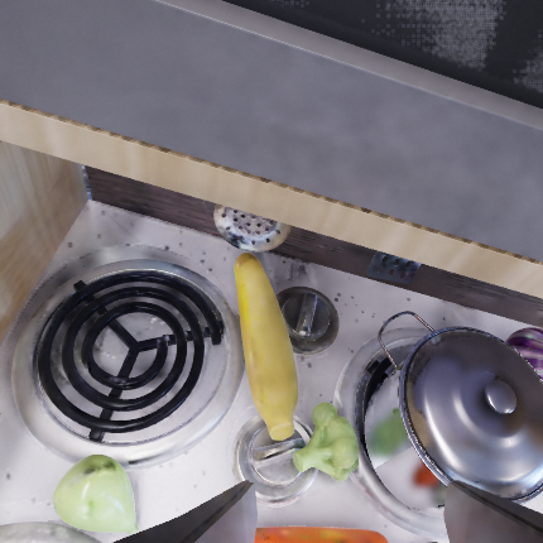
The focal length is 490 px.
Operator: Still short of the silver cookware at (x=472, y=389) after the jaws advance 6 cm straight ahead? Write 1 for yes and 0 for no.
Robot: 1
Operator: lateral offset of the silver pot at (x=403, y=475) from the end effector's fingertips.
Robot: Right by 3.6 cm.
Operator: Where is the green vegetable at (x=75, y=499) vertically relative to where my hand is pointing, in the wrist camera image?
Robot: Down by 11.1 cm.
Operator: Is the tool tip left of the green vegetable at (x=75, y=499)? Write 1 for yes and 0 for no.
Robot: 0
Operator: How far forward of the tool tip is the green broccoli, along the tool axis?
Robot: 12.3 cm.
Operator: How far must I translate sideways so my jaws align with the yellow banana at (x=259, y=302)?
Robot: Left by 4.8 cm.
Operator: Which is closer to the end-of-arm tool, pixel (x=519, y=99) or pixel (x=352, y=480)?
Robot: Pixel (x=519, y=99).
Operator: In gripper-forward terms, how far away is the silver pot from the tips?
Robot: 10.8 cm.
